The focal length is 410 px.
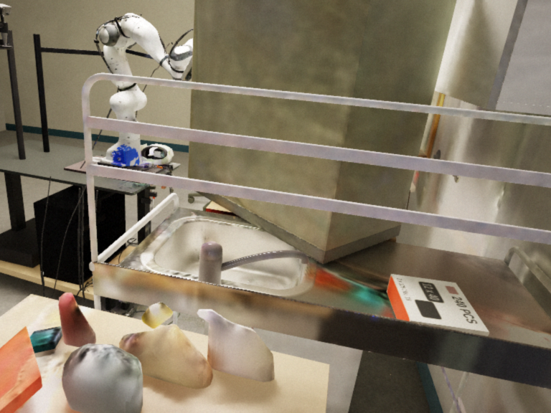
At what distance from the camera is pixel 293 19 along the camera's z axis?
107.9 cm

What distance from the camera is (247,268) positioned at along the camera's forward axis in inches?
53.04

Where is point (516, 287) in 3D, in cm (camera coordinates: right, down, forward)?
(65.0, 22.1, 117.2)

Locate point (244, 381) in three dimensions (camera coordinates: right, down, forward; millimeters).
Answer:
(-55, 304, 710)

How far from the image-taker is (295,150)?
0.74 m

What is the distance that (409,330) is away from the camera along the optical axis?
84.3cm

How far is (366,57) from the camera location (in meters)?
0.97

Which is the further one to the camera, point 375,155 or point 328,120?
point 328,120

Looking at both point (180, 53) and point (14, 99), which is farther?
point (14, 99)

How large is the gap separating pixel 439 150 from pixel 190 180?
1.86 m

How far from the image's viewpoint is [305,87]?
1.09 m

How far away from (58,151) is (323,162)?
79.87 inches

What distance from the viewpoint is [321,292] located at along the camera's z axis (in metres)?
1.02

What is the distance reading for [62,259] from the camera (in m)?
2.18

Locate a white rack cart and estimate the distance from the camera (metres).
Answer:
(331,292), 1.026 metres

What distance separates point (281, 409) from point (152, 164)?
6.551 feet

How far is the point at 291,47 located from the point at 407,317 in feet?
2.39

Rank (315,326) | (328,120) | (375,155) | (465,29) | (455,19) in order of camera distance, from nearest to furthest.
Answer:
(375,155)
(315,326)
(328,120)
(465,29)
(455,19)
